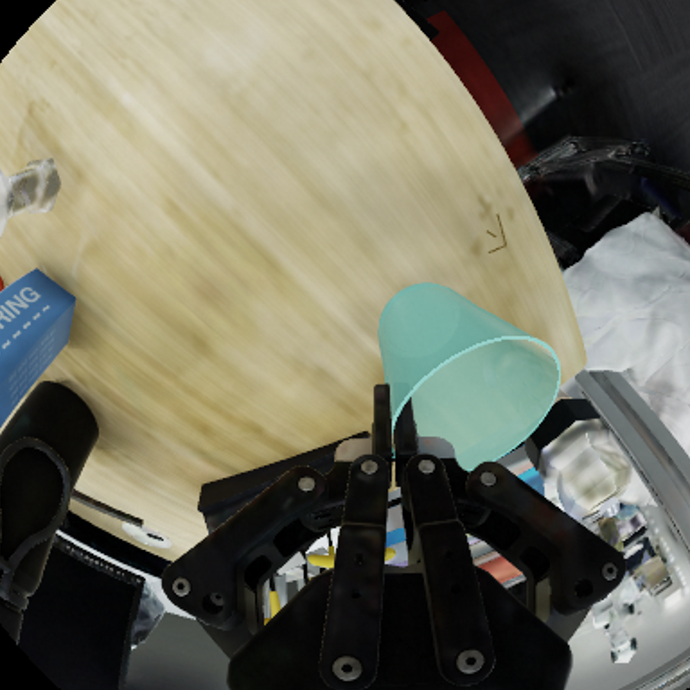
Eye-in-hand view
Is the distance from the camera to point x=239, y=428 greater than the distance to the teal cup at x=441, y=342? True or false? Answer: True
Depth estimate for the white crumpled cloth at x=653, y=286, please. Answer: 12.2 inches
I want to know how far the black water bottle at x=29, y=455 is from the camera. Answer: 6.1 inches
What is the depth value of point x=53, y=326? Answer: 6.3 inches
Are the camera and point x=171, y=44 separated by more than 3 inches? True or false? Answer: True
